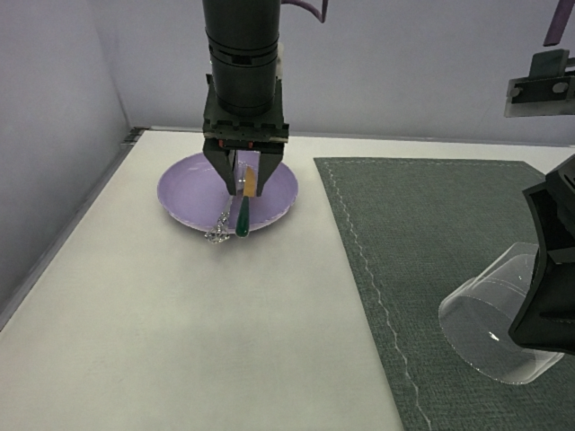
- the silver fork seen at 224,215 → the point at 70,419 length: 8.5 in.
- depth of the point at 216,194: 15.4 in.
- the point at 571,98 distance from lens: 5.6 in.
